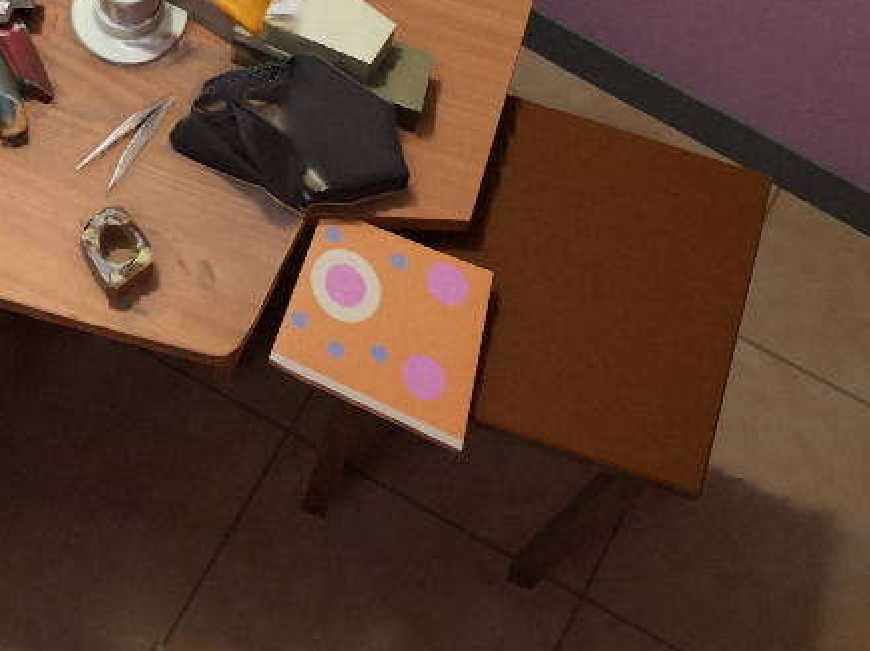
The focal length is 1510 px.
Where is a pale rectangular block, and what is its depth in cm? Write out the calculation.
Position in the image: (361, 34)
Edges: (271, 0), (390, 47)
Apparent size = √((390 - 271)² + (47 - 0)²) = 128 px
Actual size ≈ 10.6 cm
Distance = focal length × actual size / apparent size = 1510 × 10.6 / 128 = 125.0 cm
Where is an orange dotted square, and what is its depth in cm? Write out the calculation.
Position in the image: (413, 315)
Edges: (293, 292), (477, 363)
Apparent size = √((477 - 293)² + (363 - 292)²) = 197 px
Actual size ≈ 16.0 cm
Distance = focal length × actual size / apparent size = 1510 × 16.0 / 197 = 122.6 cm
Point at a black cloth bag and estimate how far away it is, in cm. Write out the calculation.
Position in the image: (263, 112)
Edges: (204, 83), (408, 181)
Apparent size = √((408 - 204)² + (181 - 83)²) = 226 px
Actual size ≈ 19.2 cm
Distance = focal length × actual size / apparent size = 1510 × 19.2 / 226 = 128.3 cm
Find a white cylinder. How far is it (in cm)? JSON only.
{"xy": [108, 22], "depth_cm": 127.2}
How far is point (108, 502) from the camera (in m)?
1.83
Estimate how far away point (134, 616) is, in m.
1.78
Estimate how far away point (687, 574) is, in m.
1.82
